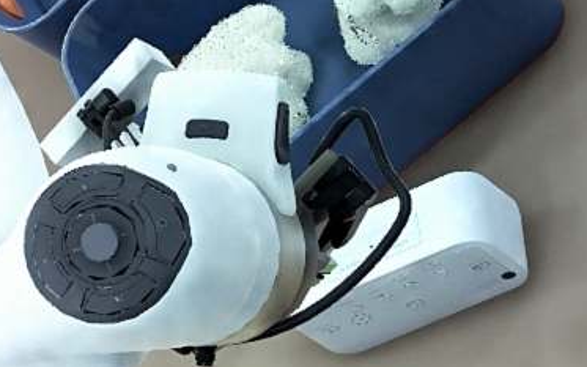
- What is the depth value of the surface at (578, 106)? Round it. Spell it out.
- one hundred seventy-one centimetres
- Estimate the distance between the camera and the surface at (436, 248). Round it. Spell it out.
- one hundred sixty-four centimetres
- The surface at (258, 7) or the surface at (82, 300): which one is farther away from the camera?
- the surface at (258, 7)
